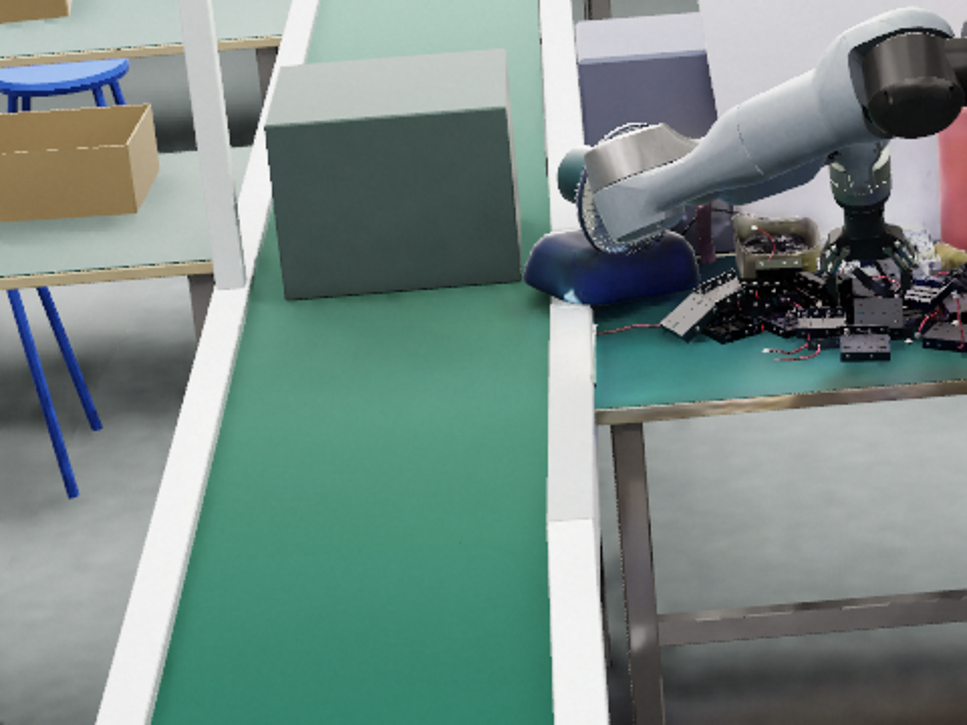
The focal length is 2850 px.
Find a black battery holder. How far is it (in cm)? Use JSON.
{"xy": [861, 343], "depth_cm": 363.5}
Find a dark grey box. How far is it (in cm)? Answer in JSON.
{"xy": [357, 196], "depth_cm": 389.7}
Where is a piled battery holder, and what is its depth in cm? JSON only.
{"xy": [718, 327], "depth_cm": 375.2}
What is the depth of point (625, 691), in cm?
435.9
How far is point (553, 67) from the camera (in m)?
4.901
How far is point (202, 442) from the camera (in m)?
3.458
